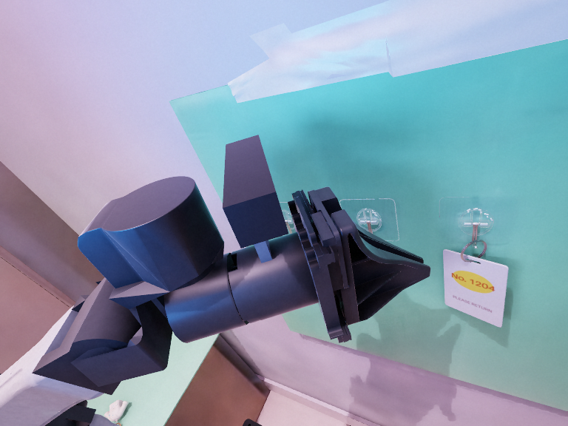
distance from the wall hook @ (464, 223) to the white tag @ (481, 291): 81 millimeters
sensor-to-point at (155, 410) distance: 660 millimeters
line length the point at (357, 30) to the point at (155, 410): 868 millimeters
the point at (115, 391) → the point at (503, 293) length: 945 millimeters
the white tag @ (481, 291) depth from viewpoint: 268 millimeters
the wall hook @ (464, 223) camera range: 242 millimeters
